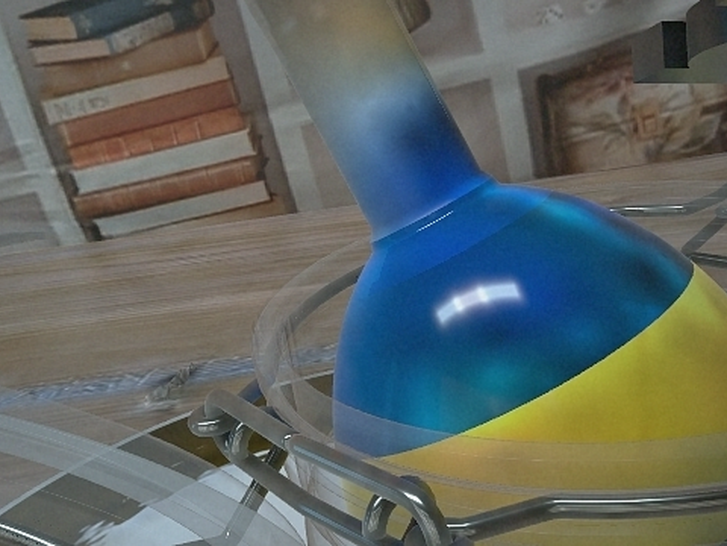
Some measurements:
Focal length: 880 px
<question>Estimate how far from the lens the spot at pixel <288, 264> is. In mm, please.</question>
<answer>507</answer>
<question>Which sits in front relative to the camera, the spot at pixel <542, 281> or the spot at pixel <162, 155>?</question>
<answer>spot at pixel <542, 281></answer>
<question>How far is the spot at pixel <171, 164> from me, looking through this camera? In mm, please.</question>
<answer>619</answer>
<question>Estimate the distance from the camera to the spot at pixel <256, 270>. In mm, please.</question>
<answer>506</answer>
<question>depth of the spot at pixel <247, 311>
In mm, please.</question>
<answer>440</answer>
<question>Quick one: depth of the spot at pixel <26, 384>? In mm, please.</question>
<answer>394</answer>
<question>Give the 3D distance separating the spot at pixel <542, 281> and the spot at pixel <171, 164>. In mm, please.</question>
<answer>554</answer>
